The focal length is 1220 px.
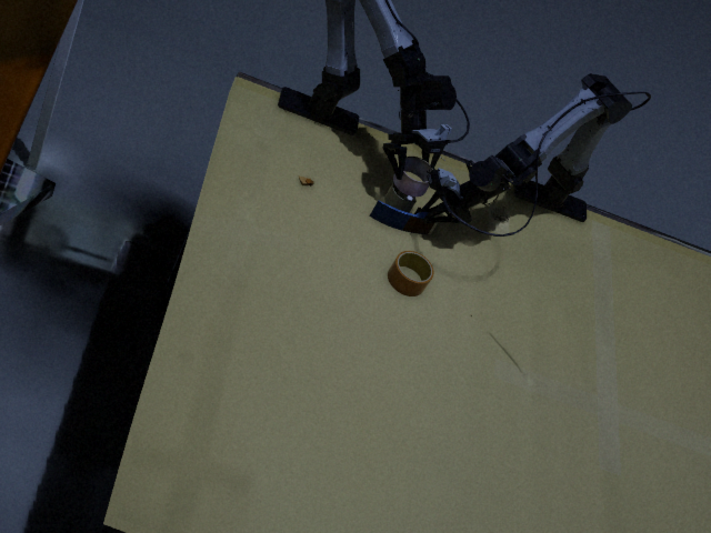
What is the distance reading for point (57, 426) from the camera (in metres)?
3.122

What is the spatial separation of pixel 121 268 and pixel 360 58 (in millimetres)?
1470

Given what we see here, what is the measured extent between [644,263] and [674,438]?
516 millimetres

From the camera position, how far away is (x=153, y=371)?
2296 mm

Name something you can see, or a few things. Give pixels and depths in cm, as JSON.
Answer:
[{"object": "blue curved panel", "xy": [387, 211], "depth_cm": 275.1}, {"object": "brown tape roll", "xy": [419, 260], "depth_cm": 269.7}, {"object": "pale hollow cylinder", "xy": [406, 187], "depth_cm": 274.3}]

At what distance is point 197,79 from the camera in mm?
4145

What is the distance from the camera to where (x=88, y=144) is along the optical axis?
377.1 cm

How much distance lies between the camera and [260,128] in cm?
282.7

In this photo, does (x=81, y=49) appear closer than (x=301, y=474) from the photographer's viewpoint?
No

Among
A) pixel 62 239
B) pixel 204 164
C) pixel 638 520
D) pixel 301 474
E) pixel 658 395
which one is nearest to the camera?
pixel 301 474

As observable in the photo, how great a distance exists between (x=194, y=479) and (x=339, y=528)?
280 mm

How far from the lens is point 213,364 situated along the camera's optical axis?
235.8 cm

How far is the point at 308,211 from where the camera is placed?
8.908 feet

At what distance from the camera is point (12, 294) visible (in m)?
3.323

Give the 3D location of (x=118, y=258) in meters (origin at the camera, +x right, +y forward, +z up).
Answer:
(-0.687, 3.537, 0.024)

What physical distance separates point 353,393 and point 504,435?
1.099 feet

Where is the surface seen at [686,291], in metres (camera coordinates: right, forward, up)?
(0.821, 3.033, -0.062)
